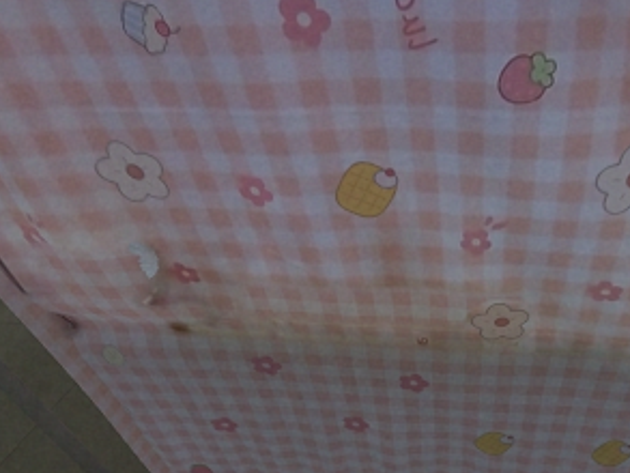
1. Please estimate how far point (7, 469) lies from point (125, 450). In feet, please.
1.0 feet
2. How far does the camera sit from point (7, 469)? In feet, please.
5.0 feet
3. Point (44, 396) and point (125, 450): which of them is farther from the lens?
point (44, 396)
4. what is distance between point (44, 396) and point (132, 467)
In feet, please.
1.5 feet
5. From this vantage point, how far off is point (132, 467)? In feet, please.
4.6 feet
